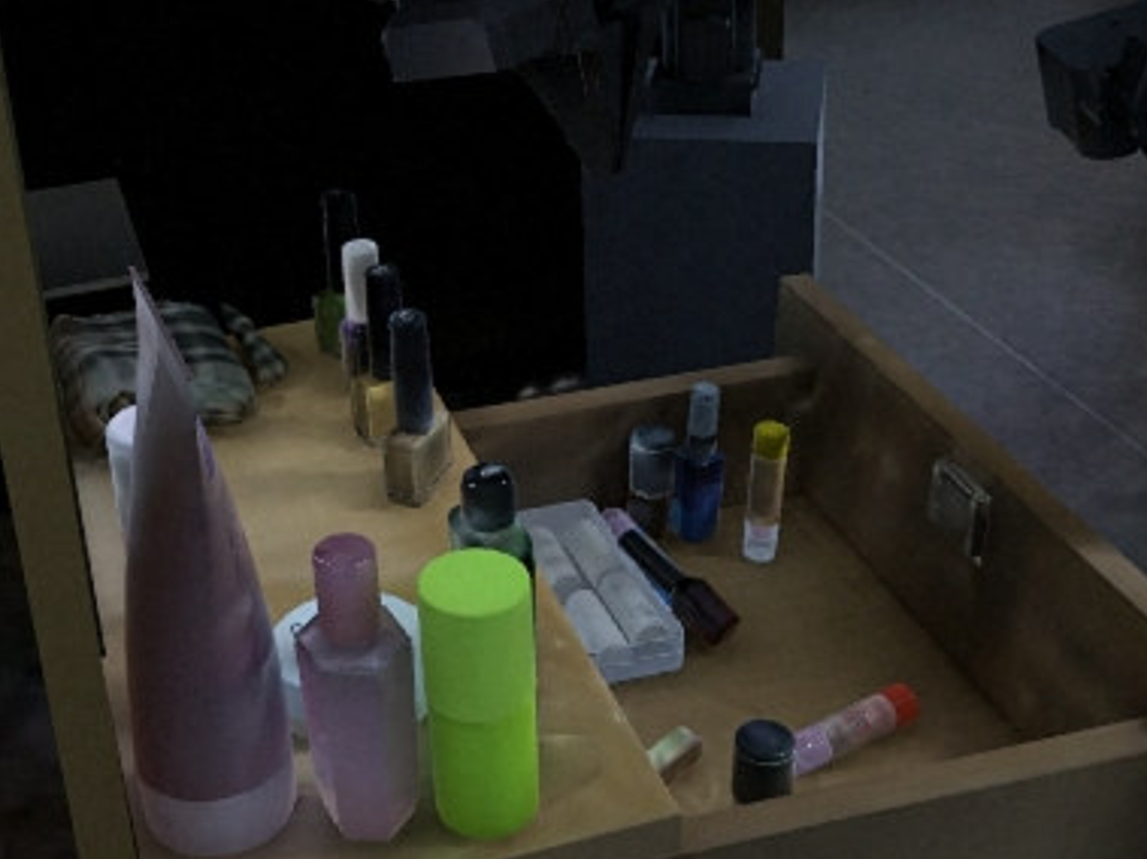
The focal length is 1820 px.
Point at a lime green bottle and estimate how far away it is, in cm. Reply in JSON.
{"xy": [497, 784], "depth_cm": 56.2}
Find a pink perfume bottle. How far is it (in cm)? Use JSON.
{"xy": [364, 760], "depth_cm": 55.7}
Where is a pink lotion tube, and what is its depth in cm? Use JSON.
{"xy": [225, 642], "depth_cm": 53.1}
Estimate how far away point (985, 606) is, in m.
0.806
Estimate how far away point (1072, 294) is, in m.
2.219
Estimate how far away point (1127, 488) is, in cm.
183.3
